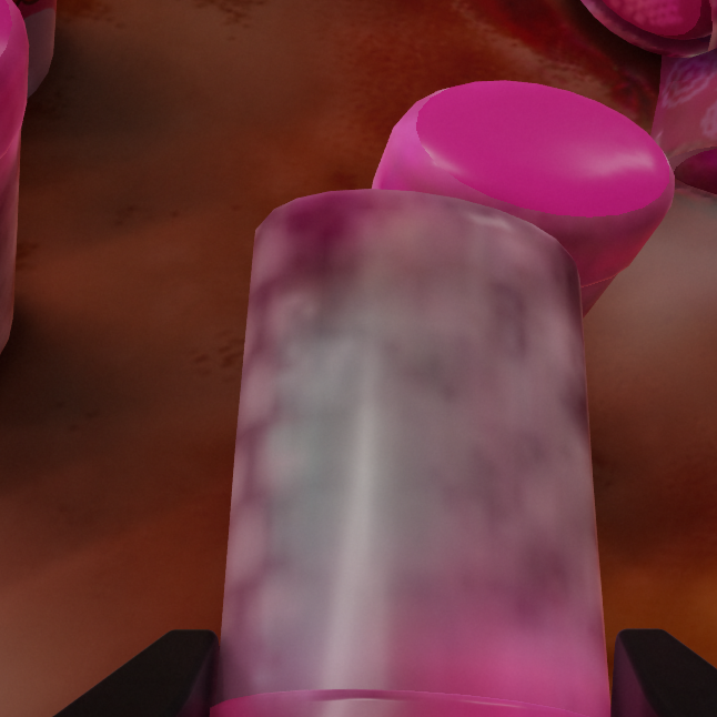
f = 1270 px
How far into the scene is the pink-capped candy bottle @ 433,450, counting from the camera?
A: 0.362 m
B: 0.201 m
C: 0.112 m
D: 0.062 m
C
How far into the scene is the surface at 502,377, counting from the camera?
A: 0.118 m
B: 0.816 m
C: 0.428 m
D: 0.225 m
A
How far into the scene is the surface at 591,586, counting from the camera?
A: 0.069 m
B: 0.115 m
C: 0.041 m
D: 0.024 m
B
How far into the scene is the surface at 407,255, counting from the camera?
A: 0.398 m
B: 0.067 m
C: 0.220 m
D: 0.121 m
D
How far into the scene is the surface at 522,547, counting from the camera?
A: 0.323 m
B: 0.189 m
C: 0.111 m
C
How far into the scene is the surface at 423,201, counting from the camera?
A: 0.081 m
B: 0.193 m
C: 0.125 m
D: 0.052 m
C
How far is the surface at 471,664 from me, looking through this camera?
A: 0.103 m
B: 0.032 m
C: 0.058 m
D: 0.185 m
A
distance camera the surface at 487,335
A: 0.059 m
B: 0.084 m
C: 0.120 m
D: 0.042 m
C
